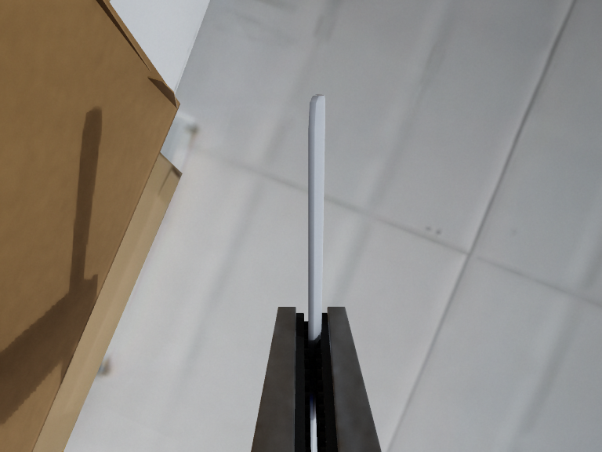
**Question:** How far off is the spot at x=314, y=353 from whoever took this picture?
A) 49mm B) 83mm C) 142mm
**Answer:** C

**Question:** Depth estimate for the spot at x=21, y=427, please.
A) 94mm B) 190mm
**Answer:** B

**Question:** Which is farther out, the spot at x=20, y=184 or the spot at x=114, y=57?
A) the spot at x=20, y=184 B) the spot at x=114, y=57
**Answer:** B

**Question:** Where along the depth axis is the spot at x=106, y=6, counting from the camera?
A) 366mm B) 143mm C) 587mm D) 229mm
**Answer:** B

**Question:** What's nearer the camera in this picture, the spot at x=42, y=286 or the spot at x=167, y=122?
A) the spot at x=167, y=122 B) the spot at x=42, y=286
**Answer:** B

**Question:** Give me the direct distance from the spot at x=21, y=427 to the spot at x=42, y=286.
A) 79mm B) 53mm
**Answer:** B

